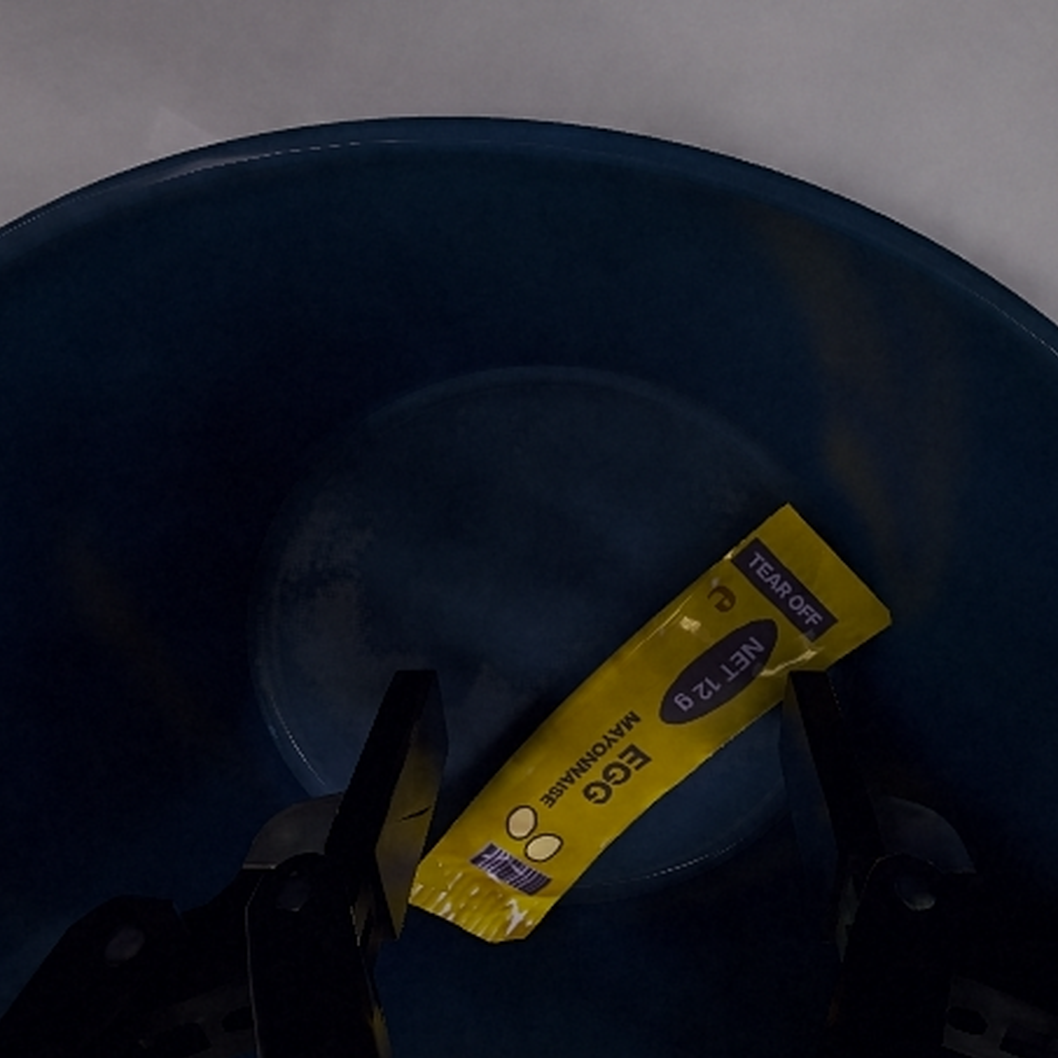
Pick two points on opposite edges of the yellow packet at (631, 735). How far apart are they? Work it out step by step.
Actual size ≈ 2.8 cm
Edge pixels: (584, 680), (674, 786)
Size in pixels = √((674 - 584)² + (786 - 680)²) = 139 px
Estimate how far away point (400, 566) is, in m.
0.141
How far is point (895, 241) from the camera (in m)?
0.063
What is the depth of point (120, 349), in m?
0.081
